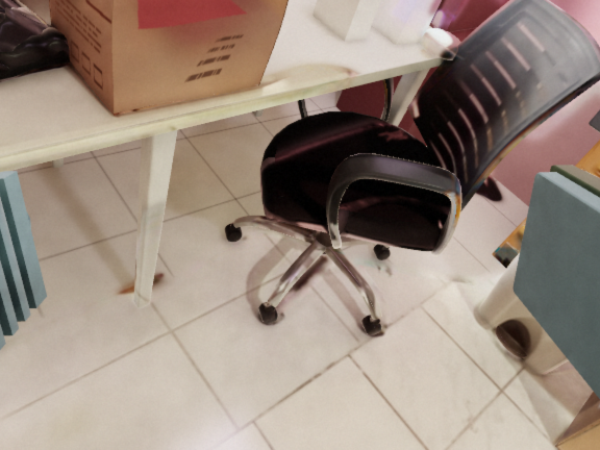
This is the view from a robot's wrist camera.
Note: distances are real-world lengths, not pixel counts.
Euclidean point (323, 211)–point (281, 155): 197 mm.
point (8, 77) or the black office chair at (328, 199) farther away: The black office chair at (328, 199).
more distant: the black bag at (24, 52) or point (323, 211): Point (323, 211).
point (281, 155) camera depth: 1218 mm.
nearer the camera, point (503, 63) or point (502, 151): Point (502, 151).
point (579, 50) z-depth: 996 mm.
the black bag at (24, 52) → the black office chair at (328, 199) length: 625 mm.
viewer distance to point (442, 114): 1349 mm.
